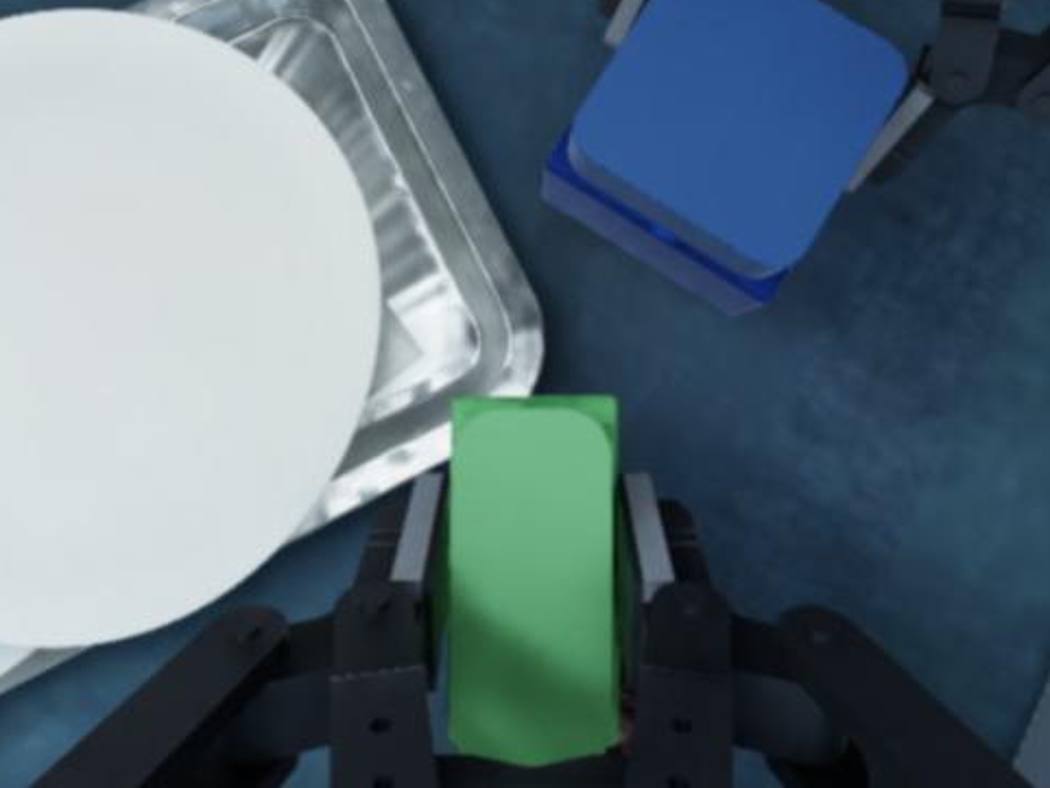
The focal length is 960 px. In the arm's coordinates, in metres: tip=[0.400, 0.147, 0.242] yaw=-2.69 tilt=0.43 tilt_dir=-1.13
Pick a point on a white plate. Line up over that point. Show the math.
White plate: pixel (156, 190)
Going straight down, the gripper lands at: (529, 467)
Gap right in the picture: about -0.130 m
Gap up in the picture: about 0.095 m
Picture right, in the arm's axes = (cos(yaw), sin(yaw)) = (cos(-2.69), sin(-2.69)) = (-0.900, -0.436)
Picture up, in the arm's axes = (-sin(yaw), cos(yaw)) = (0.436, -0.900)
Move = gap right * picture right + gap up * picture up = -0.130 * (-0.900, -0.436) + 0.095 * (0.436, -0.900) = (0.158, -0.029) m
Goal = tip + move = (0.400, 0.147) + (0.158, -0.029) = (0.558, 0.118) m
Length of the move = sqrt(0.158^2 + (-0.029)^2) = 0.161 m
Lined up to begin with (within 0.02 m)? 0.161 >= 0.02, so no
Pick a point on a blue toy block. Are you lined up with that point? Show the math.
Blue toy block: pixel (695, 123)
Going straight down, the gripper lands at: (529, 467)
Gap right in the picture: about 0.037 m
Gap up in the picture: about 0.087 m
Picture right, in the arm's axes = (cos(yaw), sin(yaw)) = (cos(-2.69), sin(-2.69)) = (-0.900, -0.436)
Picture up, in the arm's axes = (-sin(yaw), cos(yaw)) = (0.436, -0.900)
Move = gap right * picture right + gap up * picture up = 0.037 * (-0.900, -0.436) + 0.087 * (0.436, -0.900) = (0.005, -0.094) m
Goal = tip + move = (0.400, 0.147) + (0.005, -0.094) = (0.405, 0.053) m
Length of the move = sqrt(0.005^2 + (-0.094)^2) = 0.094 m
Lined up (within 0.02 m)? 0.094 >= 0.02, so no
